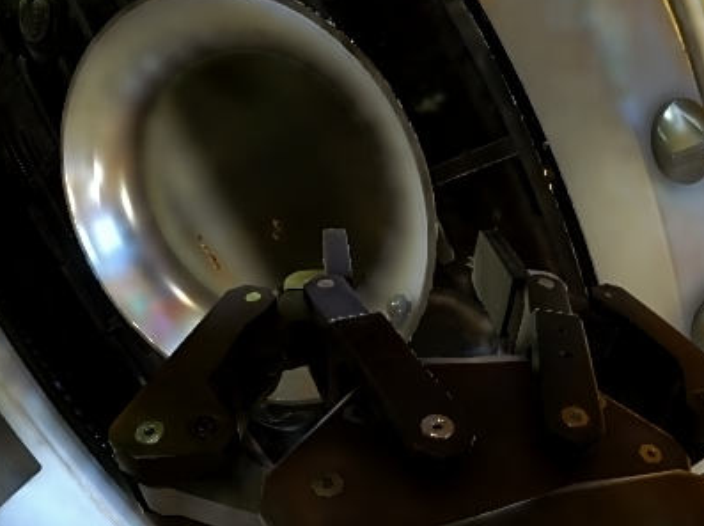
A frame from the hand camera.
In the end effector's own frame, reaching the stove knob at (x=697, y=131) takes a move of 6.1 inches to the right, 2.1 inches up and 1.6 inches forward.
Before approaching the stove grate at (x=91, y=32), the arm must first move 8.2 inches to the left and 3.8 inches up.
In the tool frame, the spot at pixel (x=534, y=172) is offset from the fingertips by 3.0 inches to the right, 0.5 inches up and 2.8 inches forward.
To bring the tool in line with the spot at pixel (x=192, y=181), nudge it left.
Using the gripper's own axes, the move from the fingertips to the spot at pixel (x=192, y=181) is 4.9 inches to the left, 0.7 inches down and 6.2 inches forward.
